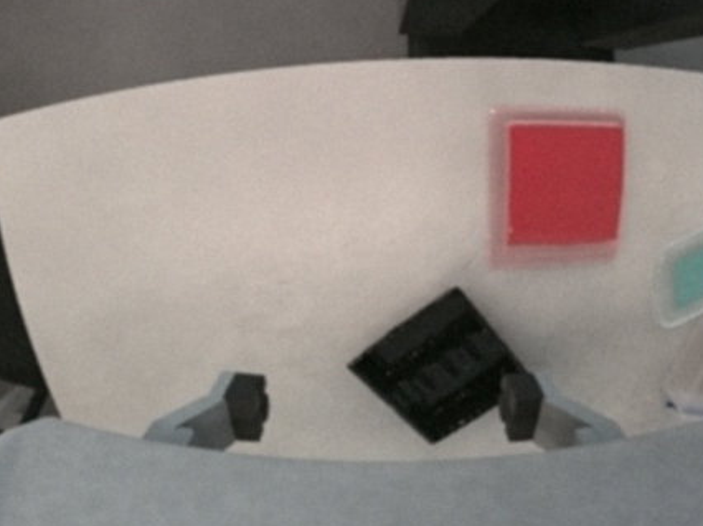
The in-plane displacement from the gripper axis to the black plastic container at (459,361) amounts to 8 cm right and 18 cm down.
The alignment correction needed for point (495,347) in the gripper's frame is 12 cm right and 16 cm down.
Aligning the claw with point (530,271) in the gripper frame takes 16 cm right and 8 cm down.
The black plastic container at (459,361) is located 35 cm from the end effector's fingertips.
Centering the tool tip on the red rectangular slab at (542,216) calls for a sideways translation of 16 cm right.
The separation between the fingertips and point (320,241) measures 32 cm.
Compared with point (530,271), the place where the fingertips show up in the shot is lower.
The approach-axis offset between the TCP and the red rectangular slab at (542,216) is 29 cm.
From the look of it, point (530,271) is 46 cm from the camera.
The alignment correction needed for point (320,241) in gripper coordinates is 6 cm left and 5 cm down.
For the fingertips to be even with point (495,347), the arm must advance 28 cm.
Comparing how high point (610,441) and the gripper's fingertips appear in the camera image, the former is lower.
